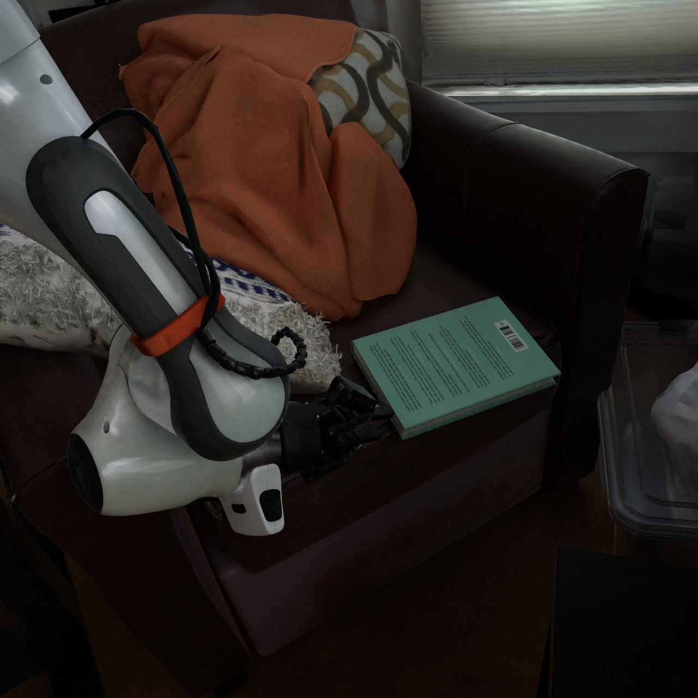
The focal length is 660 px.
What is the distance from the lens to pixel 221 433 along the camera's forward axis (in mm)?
479

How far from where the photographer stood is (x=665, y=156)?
1.465 m

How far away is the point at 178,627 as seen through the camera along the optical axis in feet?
2.996

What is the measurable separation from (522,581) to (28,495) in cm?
86.9

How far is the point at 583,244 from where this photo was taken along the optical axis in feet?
2.899

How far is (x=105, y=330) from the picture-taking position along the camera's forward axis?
730 millimetres

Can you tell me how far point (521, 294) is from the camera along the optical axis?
1.036 meters

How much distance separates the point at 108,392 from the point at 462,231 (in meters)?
0.711

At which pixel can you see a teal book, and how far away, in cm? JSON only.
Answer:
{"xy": [461, 375], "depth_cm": 87.3}

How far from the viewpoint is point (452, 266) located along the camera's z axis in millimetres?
1108

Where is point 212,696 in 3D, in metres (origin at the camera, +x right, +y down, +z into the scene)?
(-0.226, 0.576, 1.101)

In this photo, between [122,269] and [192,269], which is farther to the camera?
[192,269]

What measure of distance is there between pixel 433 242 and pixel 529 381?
0.404 metres

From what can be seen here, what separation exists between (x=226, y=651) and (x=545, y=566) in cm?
57.2

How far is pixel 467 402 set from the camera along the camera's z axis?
0.846m

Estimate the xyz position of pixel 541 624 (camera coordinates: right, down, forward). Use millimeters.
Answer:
(323, 463, 1114)

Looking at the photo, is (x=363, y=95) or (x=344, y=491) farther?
(x=363, y=95)

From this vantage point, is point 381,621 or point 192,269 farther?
point 381,621
